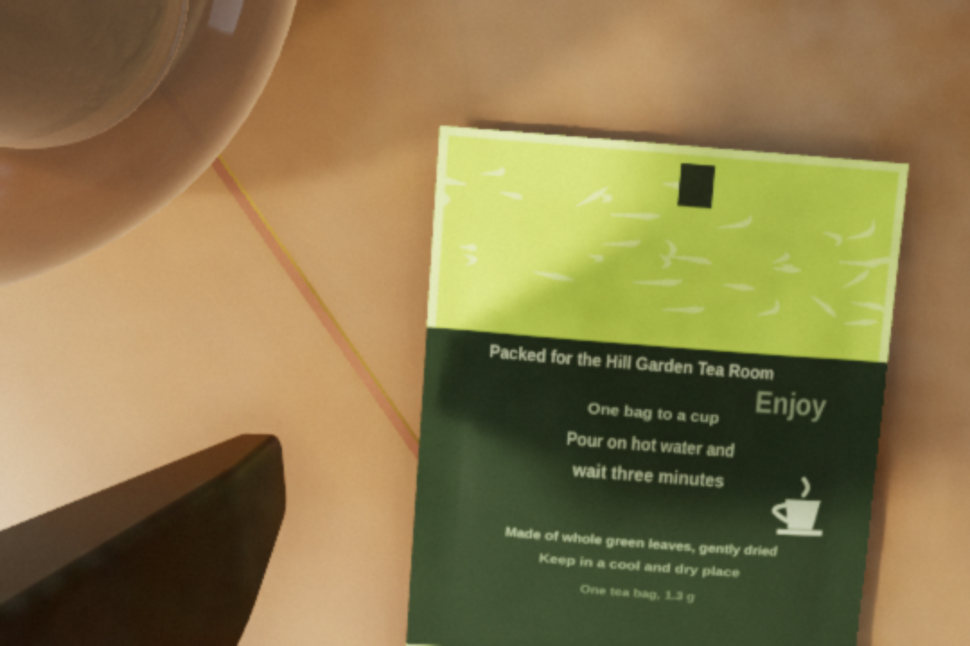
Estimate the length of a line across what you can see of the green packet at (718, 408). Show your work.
Physical span ≈ 6.4 cm
Edge pixels: (422, 385), (880, 422)
Apparent span = sqrt((880 - 422)^2 + (422 - 385)^2) = 459 px
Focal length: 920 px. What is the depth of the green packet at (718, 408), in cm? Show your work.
Distance = focal length * physical span / apparent span = 920 * 6.4 / 459 = 12.8 cm
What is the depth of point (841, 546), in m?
0.131
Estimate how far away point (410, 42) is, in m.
0.128
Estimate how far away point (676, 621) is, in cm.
13.1
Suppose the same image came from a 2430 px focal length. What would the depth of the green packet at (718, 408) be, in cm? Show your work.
Distance = focal length * physical span / apparent span = 2430 * 6.4 / 459 = 33.9 cm
